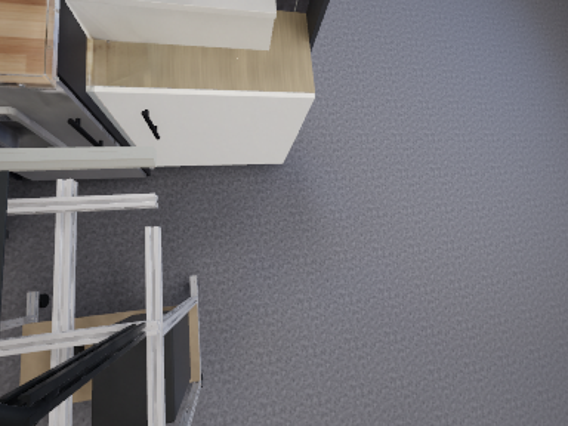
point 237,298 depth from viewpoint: 104.8 centimeters
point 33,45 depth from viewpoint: 49.2 centimeters
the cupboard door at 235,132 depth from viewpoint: 83.9 centimeters
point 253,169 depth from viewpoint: 114.0 centimeters
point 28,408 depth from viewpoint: 19.6 centimeters
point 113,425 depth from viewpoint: 62.9 centimeters
